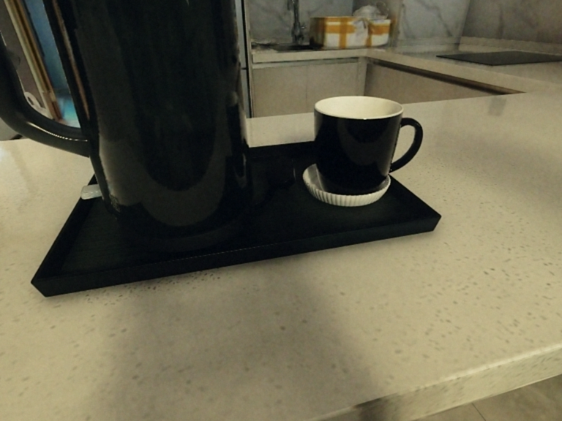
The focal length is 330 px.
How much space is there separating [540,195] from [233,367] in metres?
0.396

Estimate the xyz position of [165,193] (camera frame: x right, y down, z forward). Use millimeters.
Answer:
(-93, -14, 265)

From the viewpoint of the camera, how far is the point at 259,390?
0.192m

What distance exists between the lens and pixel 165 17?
20.9 centimetres

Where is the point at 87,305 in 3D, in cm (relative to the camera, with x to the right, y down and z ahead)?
(-14.9, 7.3, 25.2)

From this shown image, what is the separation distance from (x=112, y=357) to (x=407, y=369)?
0.187 metres

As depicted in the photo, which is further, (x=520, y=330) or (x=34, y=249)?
(x=34, y=249)

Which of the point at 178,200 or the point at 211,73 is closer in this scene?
the point at 211,73

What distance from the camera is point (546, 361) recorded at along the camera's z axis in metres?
0.219

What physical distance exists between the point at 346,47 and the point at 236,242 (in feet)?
6.263

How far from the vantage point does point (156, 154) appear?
0.249 meters

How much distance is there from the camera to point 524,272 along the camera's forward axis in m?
0.273

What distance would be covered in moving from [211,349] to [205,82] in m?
0.188

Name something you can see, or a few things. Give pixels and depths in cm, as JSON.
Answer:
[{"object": "black cup", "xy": [362, 123], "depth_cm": 30.5}, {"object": "black electric kettle", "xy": [173, 59], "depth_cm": 22.2}, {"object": "white saucer", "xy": [315, 186], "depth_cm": 39.8}, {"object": "checked container", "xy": [347, 26], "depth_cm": 184.1}]

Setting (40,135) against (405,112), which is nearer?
(40,135)

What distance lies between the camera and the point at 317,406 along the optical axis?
0.184 m

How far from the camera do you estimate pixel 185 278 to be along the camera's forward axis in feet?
0.900

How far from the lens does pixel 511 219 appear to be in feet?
1.120
